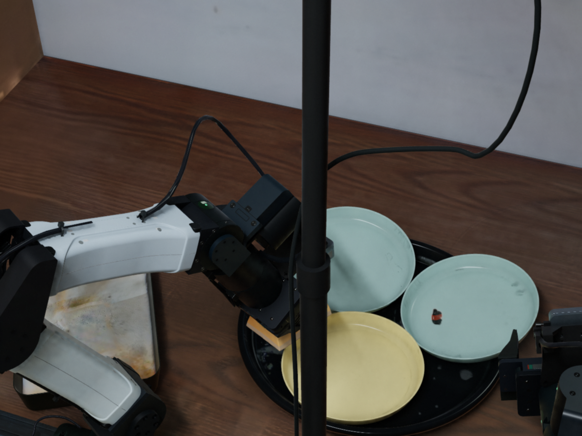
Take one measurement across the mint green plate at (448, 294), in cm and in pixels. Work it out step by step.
Actual size ≈ 18.5 cm
Opposite edges: (400, 308), (538, 308)
Size in pixels = 538 - 400 = 138 px
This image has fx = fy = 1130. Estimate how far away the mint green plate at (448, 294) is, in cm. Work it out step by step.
Depth = focal length * actual size / size in pixels = 1130 * 18.5 / 138 = 151.5 cm
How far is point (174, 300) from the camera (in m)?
1.586
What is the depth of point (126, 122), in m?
1.894
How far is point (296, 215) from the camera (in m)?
1.256
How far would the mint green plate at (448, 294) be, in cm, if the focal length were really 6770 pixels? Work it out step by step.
Depth = focal length * actual size / size in pixels = 6770 * 18.5 / 138 = 907.6 cm
